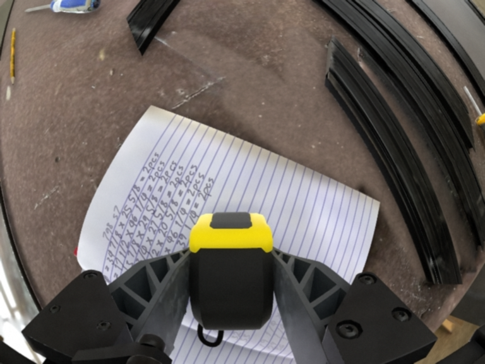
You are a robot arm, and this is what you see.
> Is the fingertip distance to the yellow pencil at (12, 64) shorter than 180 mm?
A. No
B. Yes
A
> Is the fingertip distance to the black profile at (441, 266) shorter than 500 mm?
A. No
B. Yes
B
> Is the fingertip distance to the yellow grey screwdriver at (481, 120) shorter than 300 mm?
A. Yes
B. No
B
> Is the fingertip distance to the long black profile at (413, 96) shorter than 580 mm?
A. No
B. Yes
B
